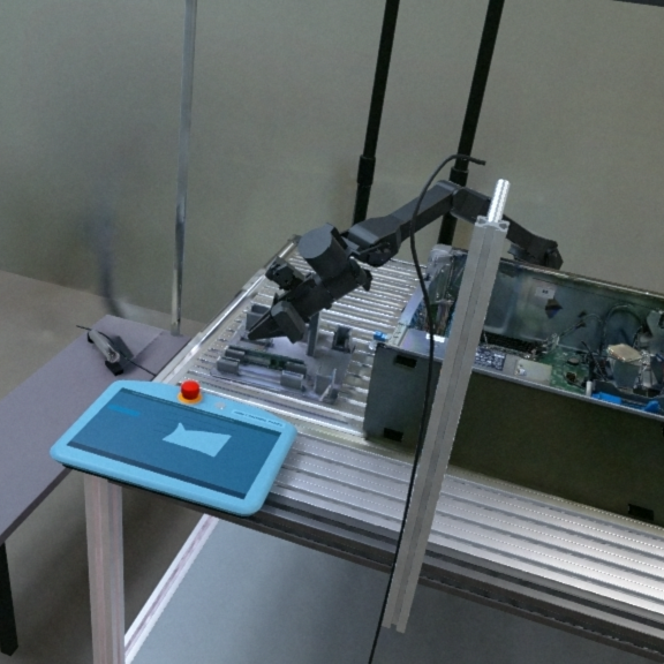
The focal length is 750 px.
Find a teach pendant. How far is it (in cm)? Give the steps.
Pixel: (125, 427)
Endpoints: (85, 411), (279, 468)
Size in the image = √((279 - 85)² + (468 - 411)²) = 202 px
Physical size ≈ 29.8 cm
Distance from the camera = focal length × physical size / size in the image = 750 × 29.8 / 202 = 110.6 cm
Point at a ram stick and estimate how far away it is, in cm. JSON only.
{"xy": [279, 362], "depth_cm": 127.8}
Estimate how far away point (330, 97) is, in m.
2.225
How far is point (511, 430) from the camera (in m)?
1.059
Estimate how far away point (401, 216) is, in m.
1.243
